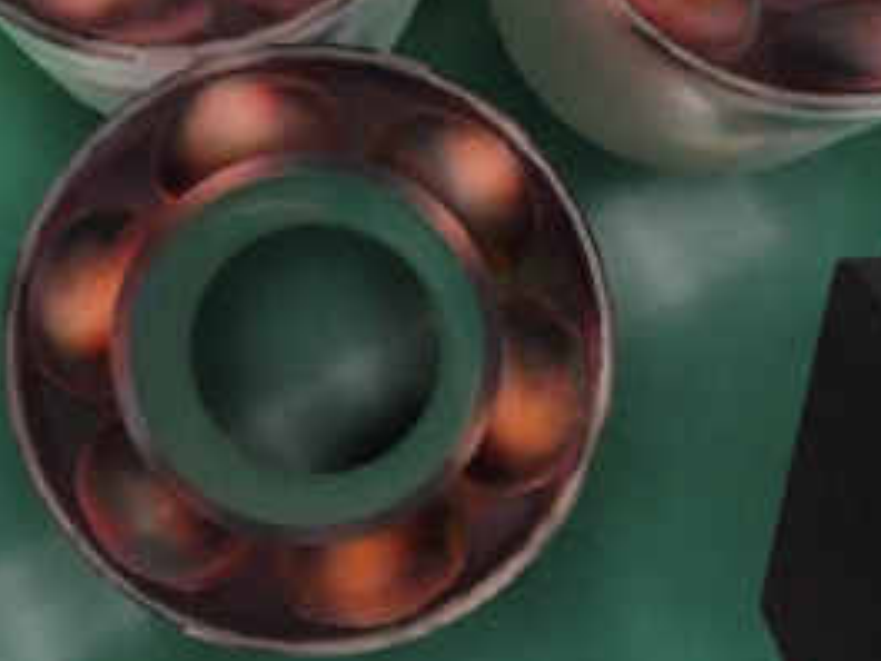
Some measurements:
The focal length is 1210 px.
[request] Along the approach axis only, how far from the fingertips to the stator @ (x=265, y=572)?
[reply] 0.7 cm
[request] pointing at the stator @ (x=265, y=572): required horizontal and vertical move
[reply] left 0.5 cm, down 1.7 cm
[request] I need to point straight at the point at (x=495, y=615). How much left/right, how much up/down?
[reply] right 1.6 cm, down 3.8 cm
